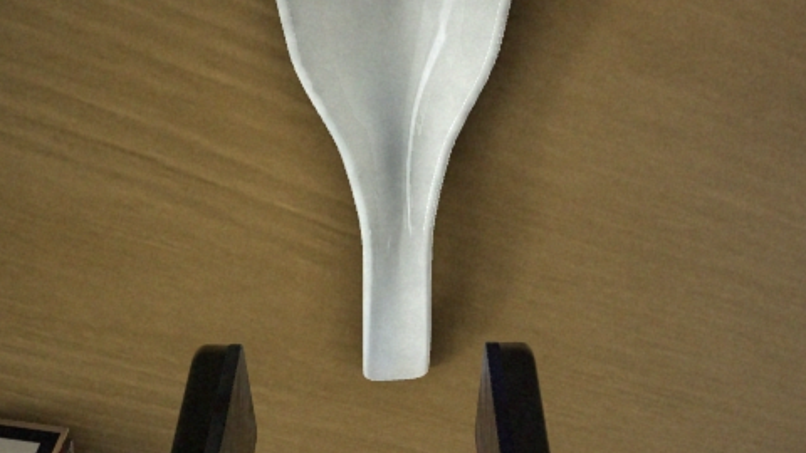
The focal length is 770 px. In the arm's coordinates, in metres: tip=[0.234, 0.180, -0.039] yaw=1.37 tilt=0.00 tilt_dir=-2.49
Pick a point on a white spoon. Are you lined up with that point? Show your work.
White spoon: at (420, 37)
Spot straight below the gripper: (373, 211)
Gap right in the picture ≈ 0.009 m
Gap up in the picture ≈ 0.032 m
Picture right, in the arm's axes = (cos(yaw), sin(yaw)) = (cos(1.37), sin(1.37)) = (0.199, 0.980)
Picture up, in the arm's axes = (-sin(yaw), cos(yaw)) = (-0.980, 0.199)
Move = gap right * picture right + gap up * picture up = 0.009 * (0.199, 0.980) + 0.032 * (-0.980, 0.199) = (-0.030, 0.015) m
Target = tip + move = (0.234, 0.180) + (-0.030, 0.015) = (0.204, 0.195) m
Distance to move = sqrt((-0.030)^2 + 0.015^2) = 0.034 m
Lined up (within 0.02 m)? 0.034 >= 0.02, so no
